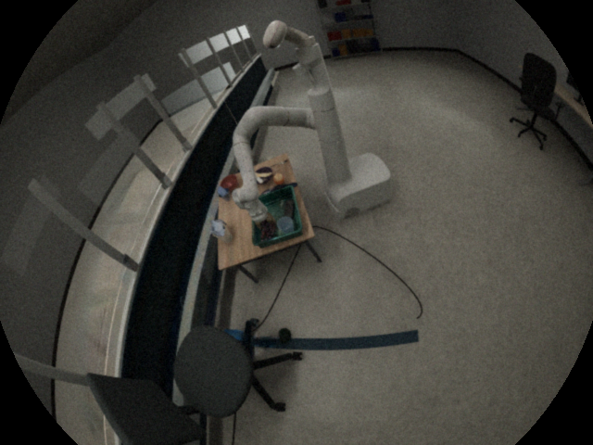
How far does the camera sit from the office chair seen at (206, 356)? (in inches)
Answer: roughly 33.3 inches
Give me the depth of the spot at pixel (130, 385). (in inches)
Answer: roughly 21.3 inches
What's farther from the viewpoint: the spot at pixel (312, 60) or the spot at pixel (341, 164)?
Answer: the spot at pixel (341, 164)
From the camera, how far is the spot at pixel (220, 227)? (in inches)
Answer: roughly 47.5 inches
